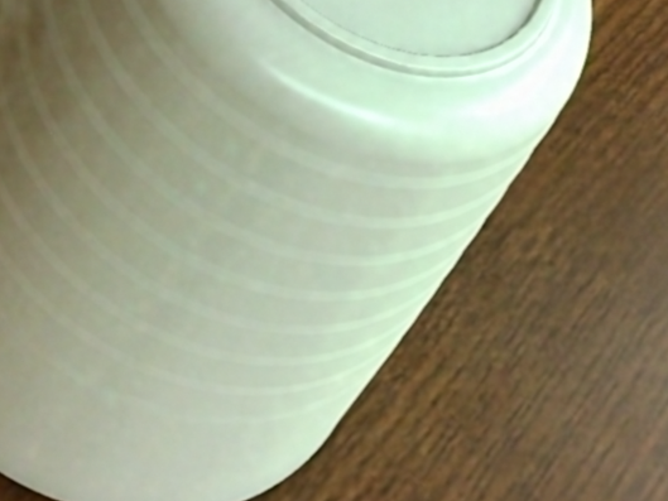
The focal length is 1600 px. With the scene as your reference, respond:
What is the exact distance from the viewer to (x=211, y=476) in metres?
0.209

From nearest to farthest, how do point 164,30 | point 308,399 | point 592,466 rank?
1. point 164,30
2. point 308,399
3. point 592,466

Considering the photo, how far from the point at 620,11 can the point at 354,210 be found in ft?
0.522

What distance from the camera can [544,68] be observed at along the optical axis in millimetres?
167

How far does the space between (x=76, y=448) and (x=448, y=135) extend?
0.233 ft

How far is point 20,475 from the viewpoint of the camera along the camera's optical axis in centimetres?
20.9

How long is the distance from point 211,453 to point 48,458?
0.021 meters

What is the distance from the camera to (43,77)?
171mm

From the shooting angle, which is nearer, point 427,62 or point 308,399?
point 427,62

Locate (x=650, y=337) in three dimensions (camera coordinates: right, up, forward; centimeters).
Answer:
(5.4, -1.5, 27.2)

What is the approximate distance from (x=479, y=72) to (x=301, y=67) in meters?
0.020

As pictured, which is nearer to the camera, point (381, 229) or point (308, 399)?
point (381, 229)

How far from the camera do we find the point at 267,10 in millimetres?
154

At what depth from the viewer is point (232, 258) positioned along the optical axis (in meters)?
0.170

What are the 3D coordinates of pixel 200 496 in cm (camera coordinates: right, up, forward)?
(-1.8, -3.3, 21.4)

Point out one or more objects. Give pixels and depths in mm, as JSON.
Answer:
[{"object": "white cup", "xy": [344, 61], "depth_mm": 155}]

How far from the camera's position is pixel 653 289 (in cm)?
27.7

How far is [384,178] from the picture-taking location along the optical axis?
0.528 feet
